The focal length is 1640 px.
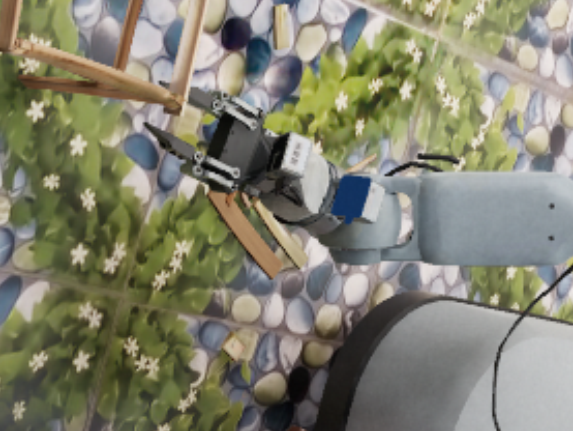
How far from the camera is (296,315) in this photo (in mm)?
2026

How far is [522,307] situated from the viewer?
236.3 cm

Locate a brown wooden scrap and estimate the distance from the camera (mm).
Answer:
[253,247], 1940 mm

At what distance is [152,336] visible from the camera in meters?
1.860

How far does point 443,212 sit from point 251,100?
1.015 feet

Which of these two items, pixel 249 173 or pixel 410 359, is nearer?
pixel 249 173

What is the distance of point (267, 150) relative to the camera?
1.638 metres

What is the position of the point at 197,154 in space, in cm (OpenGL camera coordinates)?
(-8.6, 5.9, -159.1)

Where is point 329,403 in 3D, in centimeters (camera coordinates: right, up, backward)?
(5.2, -22.6, -198.5)

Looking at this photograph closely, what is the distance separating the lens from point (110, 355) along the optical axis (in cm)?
182.1

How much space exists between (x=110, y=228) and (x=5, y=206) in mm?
145

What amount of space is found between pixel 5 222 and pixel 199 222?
0.271m

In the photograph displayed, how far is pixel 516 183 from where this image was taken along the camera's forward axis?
1.709m

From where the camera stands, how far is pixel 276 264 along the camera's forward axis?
1973 mm

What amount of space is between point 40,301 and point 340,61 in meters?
0.504

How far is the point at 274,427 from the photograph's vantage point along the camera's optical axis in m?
2.031
